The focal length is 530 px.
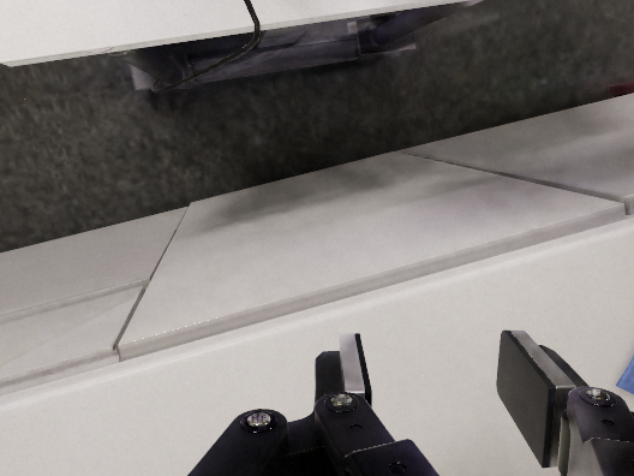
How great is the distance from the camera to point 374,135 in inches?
49.74

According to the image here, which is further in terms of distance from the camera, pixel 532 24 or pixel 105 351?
pixel 532 24

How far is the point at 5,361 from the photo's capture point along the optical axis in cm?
45.1

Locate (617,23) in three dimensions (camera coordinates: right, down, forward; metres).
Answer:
(0.740, -0.527, 1.291)

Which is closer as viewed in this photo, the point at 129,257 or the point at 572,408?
the point at 572,408

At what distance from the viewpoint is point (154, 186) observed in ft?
3.99

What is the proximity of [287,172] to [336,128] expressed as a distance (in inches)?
6.10

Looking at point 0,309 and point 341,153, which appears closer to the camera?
point 0,309

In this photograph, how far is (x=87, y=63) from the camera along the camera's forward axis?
1141 millimetres

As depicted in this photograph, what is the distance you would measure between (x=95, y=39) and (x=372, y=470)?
458mm

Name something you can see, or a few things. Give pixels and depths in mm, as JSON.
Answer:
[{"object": "cabinet door", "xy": [598, 141], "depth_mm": 734}]

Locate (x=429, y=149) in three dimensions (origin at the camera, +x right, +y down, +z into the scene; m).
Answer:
(0.223, -0.175, 1.053)

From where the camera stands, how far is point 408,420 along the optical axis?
16.08 inches

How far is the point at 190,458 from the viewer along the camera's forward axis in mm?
388

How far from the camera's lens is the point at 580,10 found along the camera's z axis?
1.27 m

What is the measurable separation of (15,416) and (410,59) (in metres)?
1.11

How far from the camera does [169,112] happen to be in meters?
1.19

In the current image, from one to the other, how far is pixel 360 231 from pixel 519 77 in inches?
36.05
